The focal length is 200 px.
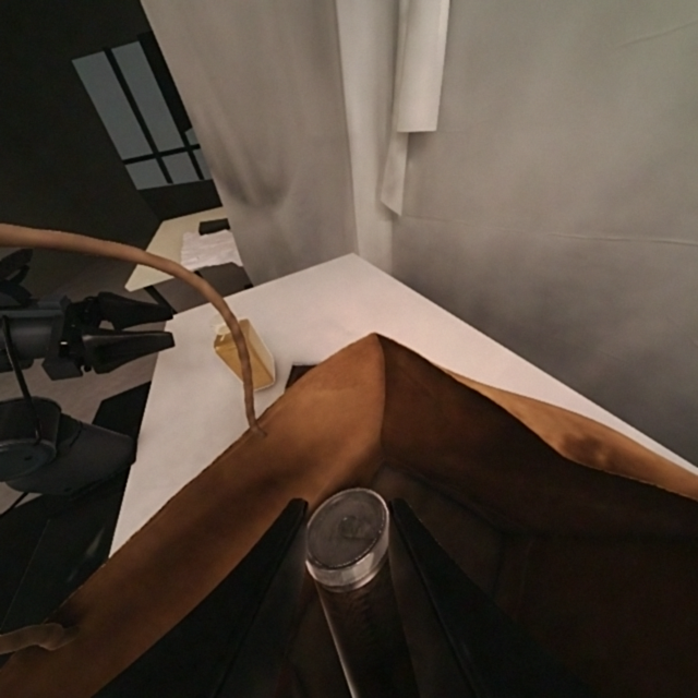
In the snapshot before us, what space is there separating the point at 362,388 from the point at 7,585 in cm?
64.3

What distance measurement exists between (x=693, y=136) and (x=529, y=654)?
658 mm

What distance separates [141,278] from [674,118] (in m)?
1.601

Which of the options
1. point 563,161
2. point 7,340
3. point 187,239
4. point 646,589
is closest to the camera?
point 646,589

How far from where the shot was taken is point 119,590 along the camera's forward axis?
6.8cm

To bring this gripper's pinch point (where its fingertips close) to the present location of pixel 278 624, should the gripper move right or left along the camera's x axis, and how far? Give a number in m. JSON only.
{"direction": "left", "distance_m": 0.018}

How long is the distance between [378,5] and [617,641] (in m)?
1.107

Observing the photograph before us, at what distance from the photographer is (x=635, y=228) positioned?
0.375 metres

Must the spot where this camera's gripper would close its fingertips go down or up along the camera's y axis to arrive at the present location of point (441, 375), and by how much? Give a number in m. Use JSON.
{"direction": "up", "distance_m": 0.054}

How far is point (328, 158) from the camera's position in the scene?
2.181 ft

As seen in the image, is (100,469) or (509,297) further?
(509,297)

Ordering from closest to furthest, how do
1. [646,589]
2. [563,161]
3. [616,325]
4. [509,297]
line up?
1. [646,589]
2. [563,161]
3. [616,325]
4. [509,297]

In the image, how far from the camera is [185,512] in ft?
0.254

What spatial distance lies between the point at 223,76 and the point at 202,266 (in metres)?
0.704

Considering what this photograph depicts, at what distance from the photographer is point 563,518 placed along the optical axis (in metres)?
0.139

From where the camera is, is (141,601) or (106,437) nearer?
(141,601)

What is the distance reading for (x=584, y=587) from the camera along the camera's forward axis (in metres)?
0.122

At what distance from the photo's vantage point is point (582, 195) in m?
0.409

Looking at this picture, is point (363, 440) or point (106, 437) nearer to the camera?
point (363, 440)

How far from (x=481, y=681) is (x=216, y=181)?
831mm

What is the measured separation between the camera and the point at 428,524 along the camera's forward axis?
0.246 m

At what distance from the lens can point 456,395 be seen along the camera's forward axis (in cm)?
11.7

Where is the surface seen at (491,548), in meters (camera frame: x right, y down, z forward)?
(0.160, 0.223, 0.226)

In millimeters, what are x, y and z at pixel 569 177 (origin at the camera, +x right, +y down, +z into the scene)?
(451, -351, 412)

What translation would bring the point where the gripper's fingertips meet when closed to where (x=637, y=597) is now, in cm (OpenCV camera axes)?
(14.1, 5.3, 1.7)

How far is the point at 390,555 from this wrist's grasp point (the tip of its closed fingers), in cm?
1.8

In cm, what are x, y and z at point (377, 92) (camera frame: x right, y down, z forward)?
(8.9, -78.8, 61.9)
